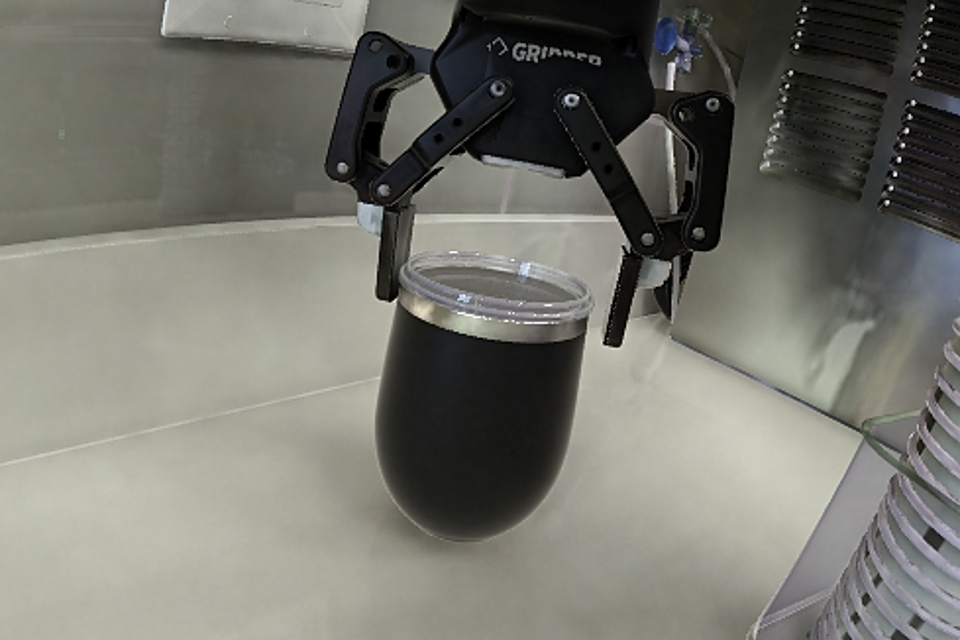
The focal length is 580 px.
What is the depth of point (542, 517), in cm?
28.3
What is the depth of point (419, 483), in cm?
22.0
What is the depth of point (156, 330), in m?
0.247
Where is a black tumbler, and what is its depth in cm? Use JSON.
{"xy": [478, 417], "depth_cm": 20.6}
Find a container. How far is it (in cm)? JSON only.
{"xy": [931, 593], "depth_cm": 14.4}
